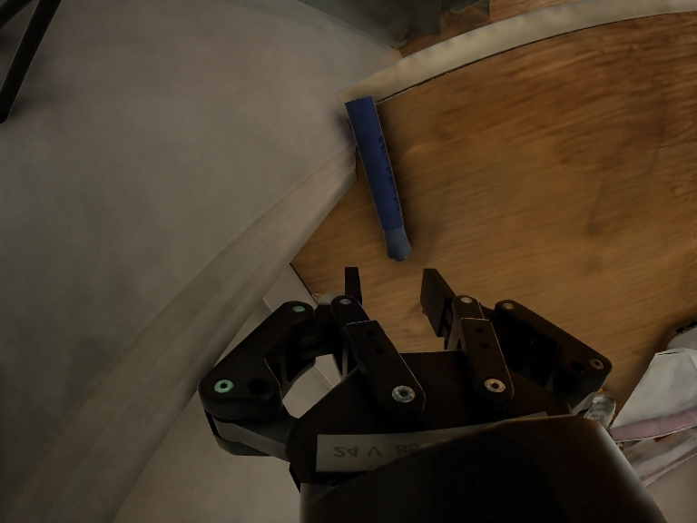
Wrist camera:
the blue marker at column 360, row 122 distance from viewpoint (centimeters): 17.7
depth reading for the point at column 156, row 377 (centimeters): 6.2
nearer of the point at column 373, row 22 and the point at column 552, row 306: point at column 552, row 306
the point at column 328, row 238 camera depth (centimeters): 25.5
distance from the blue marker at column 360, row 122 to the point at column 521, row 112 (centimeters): 10.3
